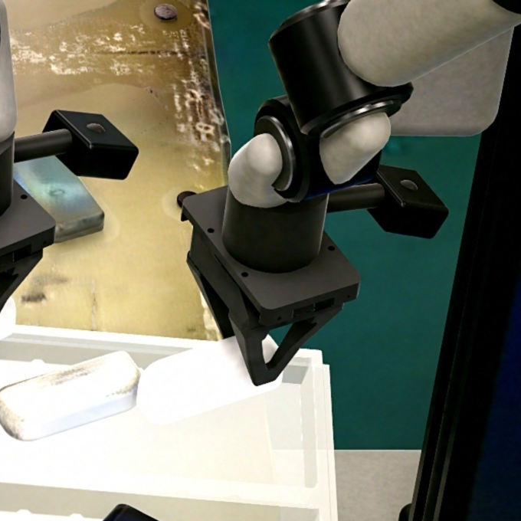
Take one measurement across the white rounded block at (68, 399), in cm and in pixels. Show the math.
Physical size ≈ 3.6 cm
Endpoints: (59, 369), (77, 427)
Size in the image = √((77 - 59)² + (427 - 369)²) = 61 px
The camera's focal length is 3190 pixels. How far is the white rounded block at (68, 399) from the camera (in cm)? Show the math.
Depth = focal length · physical size / size in the image = 3190 · 3.6 / 61 = 188.3 cm
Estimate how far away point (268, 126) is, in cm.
172.1
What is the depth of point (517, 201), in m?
2.120
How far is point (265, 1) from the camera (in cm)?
342.2
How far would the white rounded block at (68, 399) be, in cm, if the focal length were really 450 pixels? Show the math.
Depth = focal length · physical size / size in the image = 450 · 3.6 / 61 = 26.6 cm
